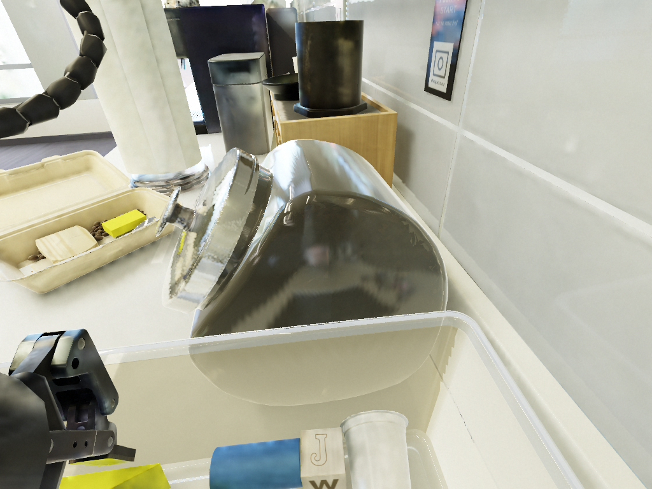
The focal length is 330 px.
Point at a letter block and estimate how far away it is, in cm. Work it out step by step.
Position in the image: (324, 442)
Endpoints: (300, 458), (344, 458)
Size in the image = 344 - 300 = 44 px
Physical size: about 2.9 cm
Distance from the camera = focal length * physical size / size in the image = 330 * 2.9 / 44 = 21.8 cm
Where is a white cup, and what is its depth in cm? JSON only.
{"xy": [379, 470], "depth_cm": 20.2}
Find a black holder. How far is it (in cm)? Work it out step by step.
Position in the image: (338, 59)
Endpoints: (298, 70), (362, 67)
Size in the image = sqrt((362 - 298)^2 + (70 - 67)^2) = 64 px
Physical size: about 6.4 cm
Distance from the camera = focal length * physical size / size in the image = 330 * 6.4 / 64 = 33.0 cm
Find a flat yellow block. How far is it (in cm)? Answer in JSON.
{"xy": [121, 224], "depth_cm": 52.8}
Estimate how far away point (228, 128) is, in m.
0.797
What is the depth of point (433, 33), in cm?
26.8
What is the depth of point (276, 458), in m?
0.215
